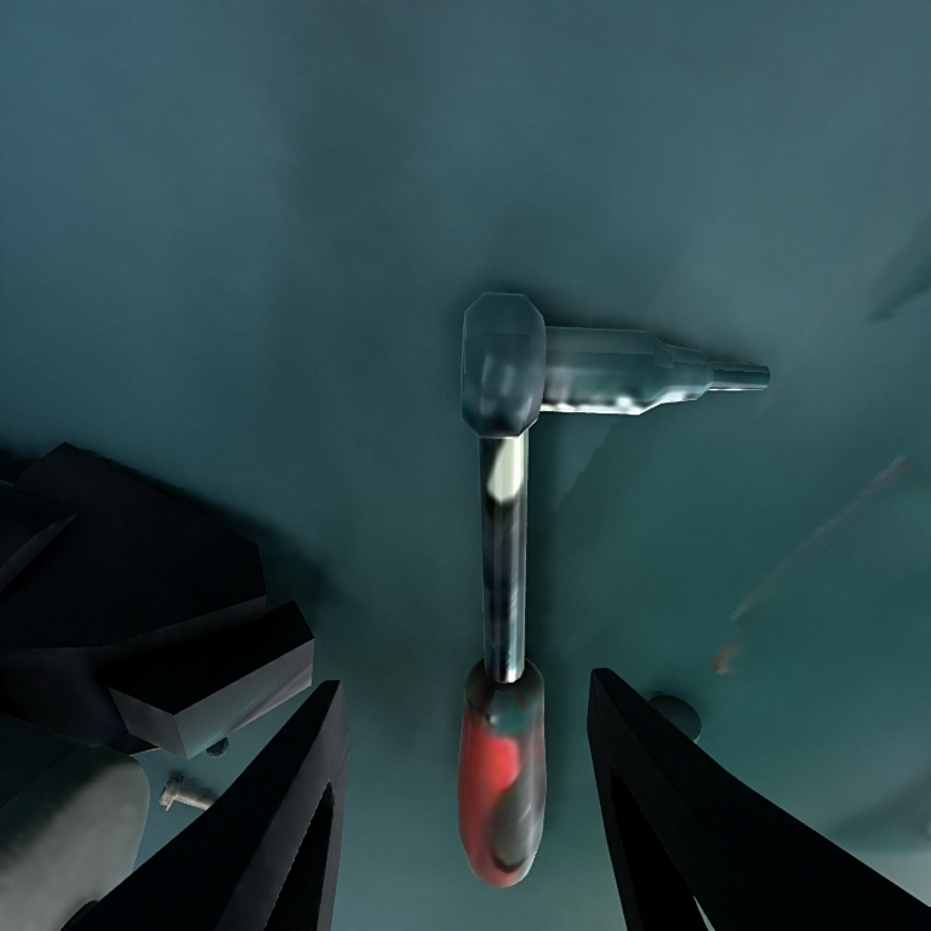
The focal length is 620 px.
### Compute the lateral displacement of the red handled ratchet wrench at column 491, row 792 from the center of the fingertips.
1 centimeter right.

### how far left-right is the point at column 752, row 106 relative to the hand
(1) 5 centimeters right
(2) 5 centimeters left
1

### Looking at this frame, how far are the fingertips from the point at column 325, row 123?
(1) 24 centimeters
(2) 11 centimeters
2

